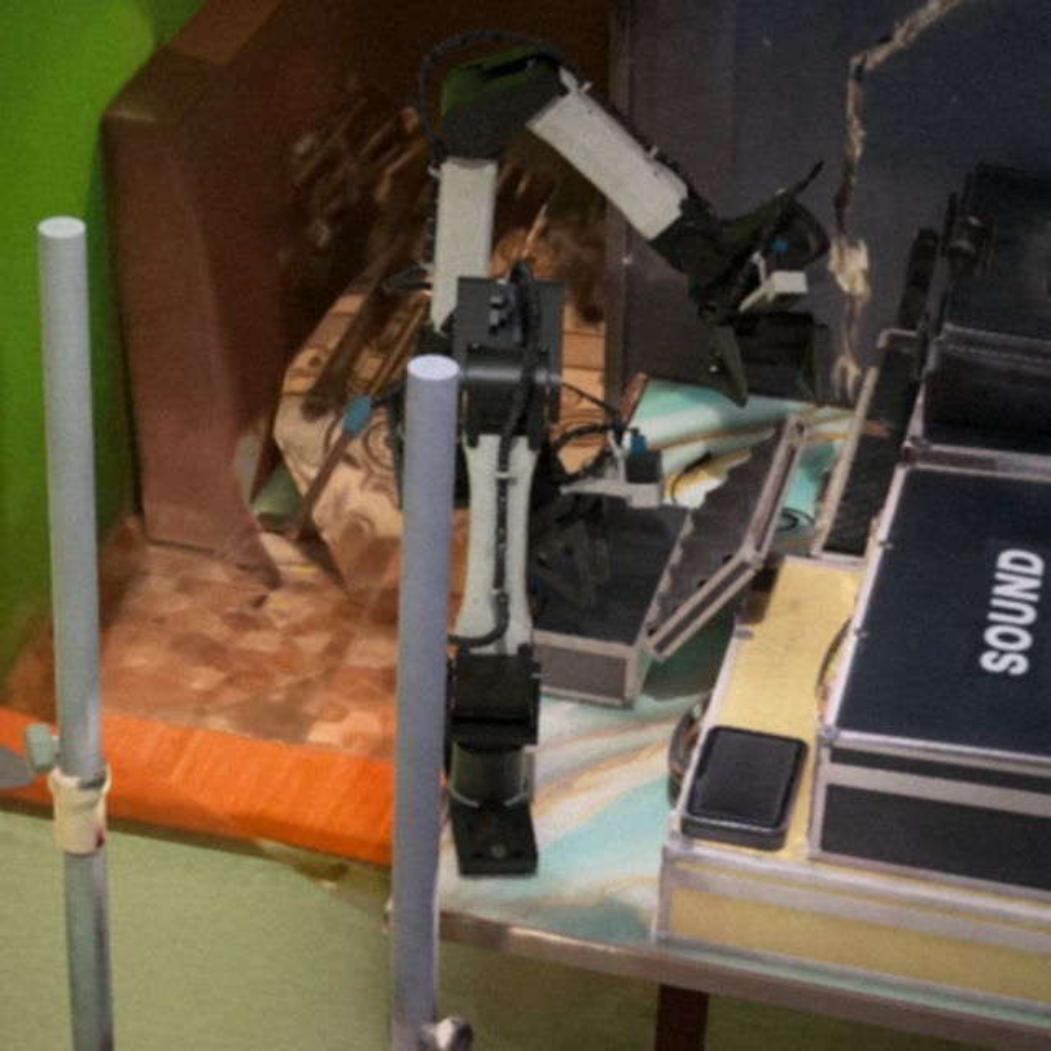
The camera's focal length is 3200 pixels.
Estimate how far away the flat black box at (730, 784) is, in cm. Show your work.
Actual size ≈ 8.9 cm
Endpoints: (691, 777), (797, 798)
Size in pixels = √((797 - 691)² + (798 - 777)²) = 108 px
Distance from the camera = focal length · actual size / size in pixels = 3200 · 8.9 / 108 = 263.7 cm
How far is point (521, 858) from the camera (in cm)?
269.0
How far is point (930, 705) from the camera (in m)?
2.550
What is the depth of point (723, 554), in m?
2.838
